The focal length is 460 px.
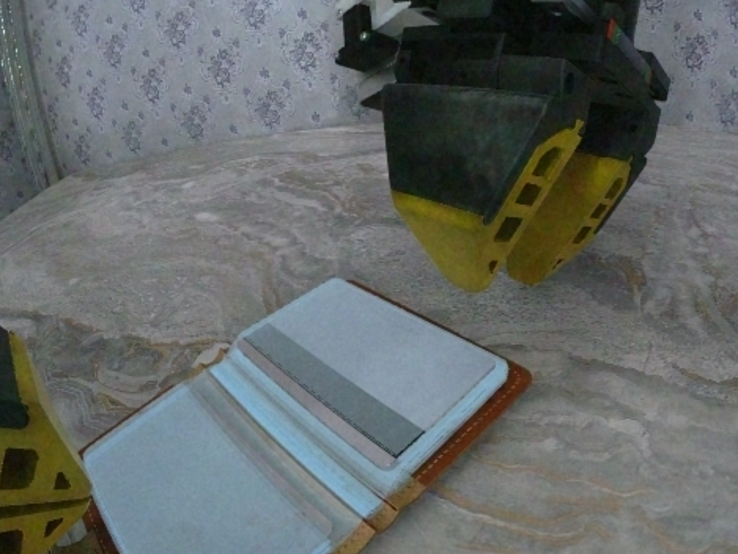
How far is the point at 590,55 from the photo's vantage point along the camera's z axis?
0.104 metres

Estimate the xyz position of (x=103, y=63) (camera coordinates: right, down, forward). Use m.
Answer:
(-0.394, -0.304, 0.546)

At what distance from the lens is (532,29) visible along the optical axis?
0.116 meters

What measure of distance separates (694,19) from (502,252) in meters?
0.500

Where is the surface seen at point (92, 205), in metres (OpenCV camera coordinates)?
(-0.308, -0.080, 0.445)

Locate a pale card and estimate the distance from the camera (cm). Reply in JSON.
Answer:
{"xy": [353, 436], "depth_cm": 12.8}

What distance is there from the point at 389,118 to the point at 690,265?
177 mm

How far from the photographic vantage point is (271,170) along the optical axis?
16.37 inches

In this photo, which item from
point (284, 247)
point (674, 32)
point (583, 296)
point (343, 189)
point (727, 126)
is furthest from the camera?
point (727, 126)

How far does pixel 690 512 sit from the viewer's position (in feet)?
0.312

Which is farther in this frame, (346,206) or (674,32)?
(674,32)

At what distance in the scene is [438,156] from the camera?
0.124m

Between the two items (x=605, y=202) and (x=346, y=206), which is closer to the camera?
(x=605, y=202)

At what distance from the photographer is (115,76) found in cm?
55.4

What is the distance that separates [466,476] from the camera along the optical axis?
125 millimetres

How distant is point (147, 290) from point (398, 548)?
0.697 ft

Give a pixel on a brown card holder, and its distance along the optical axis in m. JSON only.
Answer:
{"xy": [161, 491], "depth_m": 0.125}

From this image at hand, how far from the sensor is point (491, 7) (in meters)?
0.103

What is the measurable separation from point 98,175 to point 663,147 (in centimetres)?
70.2
